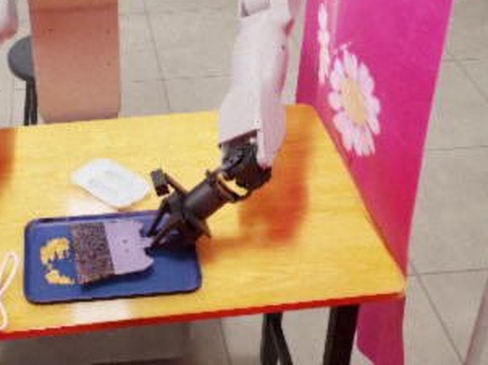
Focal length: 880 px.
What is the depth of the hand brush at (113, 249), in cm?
154.3
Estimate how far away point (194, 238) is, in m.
1.527
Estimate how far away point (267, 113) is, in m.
1.521
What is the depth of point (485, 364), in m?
2.278
